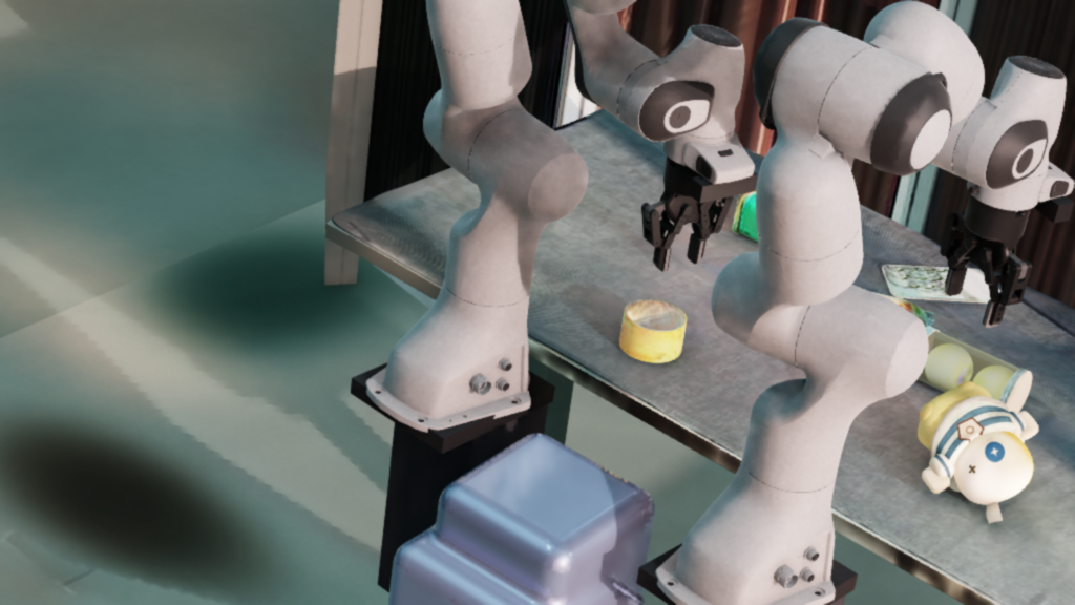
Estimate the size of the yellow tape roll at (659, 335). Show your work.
Real size ≈ 8.6 cm
Edges: (621, 325), (684, 335)
Apparent size = √((684 - 621)² + (335 - 325)²) = 64 px
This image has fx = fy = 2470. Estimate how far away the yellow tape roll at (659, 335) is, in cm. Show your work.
Depth = focal length × real size / apparent size = 2470 × 8.6 / 64 = 331.9 cm
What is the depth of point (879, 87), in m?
2.478
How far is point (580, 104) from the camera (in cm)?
422.9
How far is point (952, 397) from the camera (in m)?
3.127
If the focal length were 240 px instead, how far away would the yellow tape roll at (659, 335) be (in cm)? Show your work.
Depth = focal length × real size / apparent size = 240 × 8.6 / 64 = 32.2 cm
